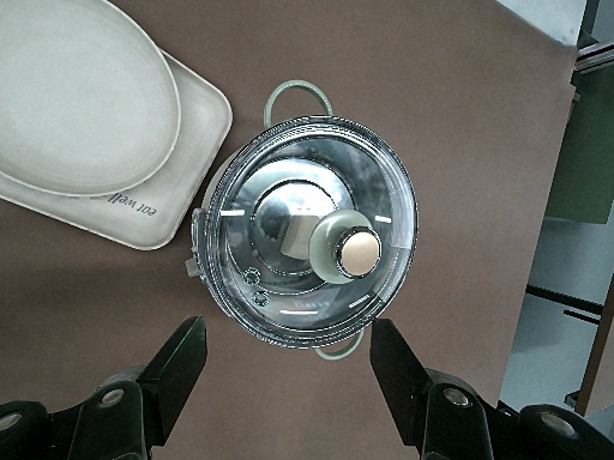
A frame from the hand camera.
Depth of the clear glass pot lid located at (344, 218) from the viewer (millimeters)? Looks like 226 mm.
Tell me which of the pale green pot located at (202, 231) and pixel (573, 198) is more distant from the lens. Probably pixel (573, 198).
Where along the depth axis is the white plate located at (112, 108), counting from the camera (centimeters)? 27.3 cm, roughly.
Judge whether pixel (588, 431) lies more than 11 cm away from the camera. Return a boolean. false
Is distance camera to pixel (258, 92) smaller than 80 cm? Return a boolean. true
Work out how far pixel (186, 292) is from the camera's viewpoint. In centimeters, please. Pixel (186, 292) sits about 33.7 cm away.
